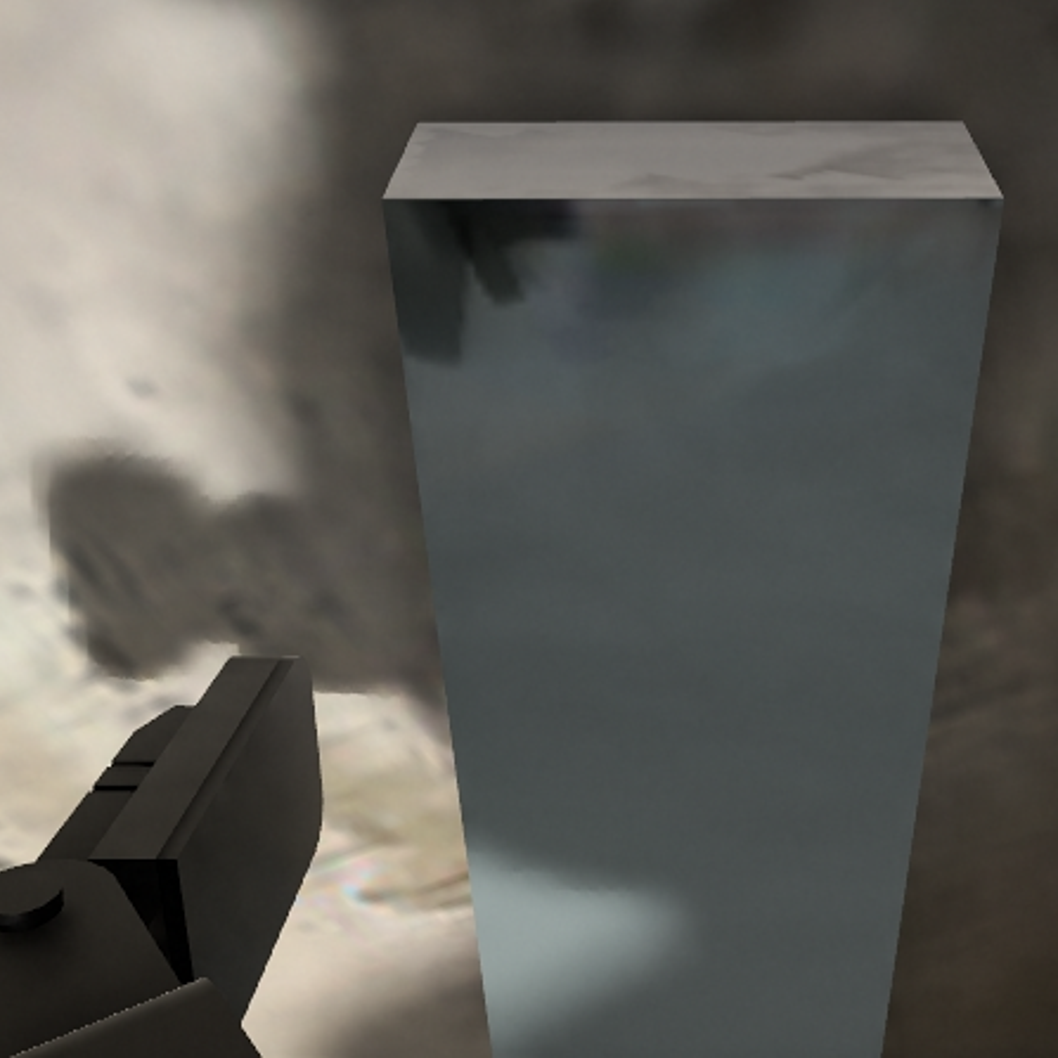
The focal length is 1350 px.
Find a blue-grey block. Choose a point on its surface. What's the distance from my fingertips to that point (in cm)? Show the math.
Where the fingertips would meet: pixel (705, 718), depth ≈ 14.2 cm
Blue-grey block: pixel (723, 299), depth ≈ 11.4 cm
Forward = object depth − fingertip depth = 11.4 − 14.2 = -2.8 cm
Right of the fingertips ≈ 0.1 cm
Down from the fingertips ≈ -4.0 cm
Straight-line distance = √(forward² + right² + down²) = √((-2.8)² + 0.1² + (-4.0)²) = 4.9 cm
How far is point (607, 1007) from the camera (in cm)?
16.9
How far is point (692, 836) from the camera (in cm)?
15.1
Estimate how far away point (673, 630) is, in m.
0.135
